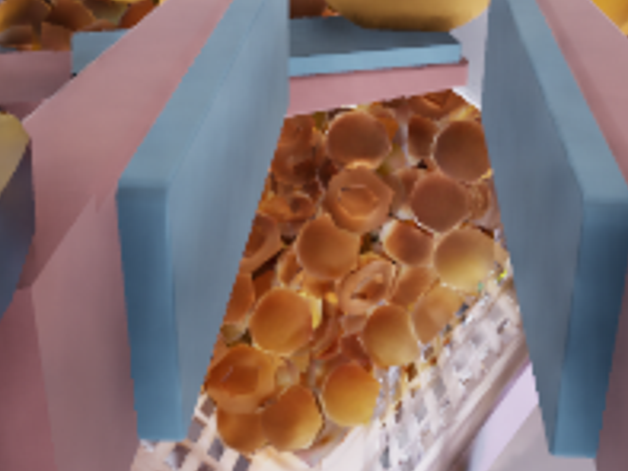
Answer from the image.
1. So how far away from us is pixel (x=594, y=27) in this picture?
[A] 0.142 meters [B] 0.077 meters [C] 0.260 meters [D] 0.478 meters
B
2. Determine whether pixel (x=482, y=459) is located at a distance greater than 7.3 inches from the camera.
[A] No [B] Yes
B
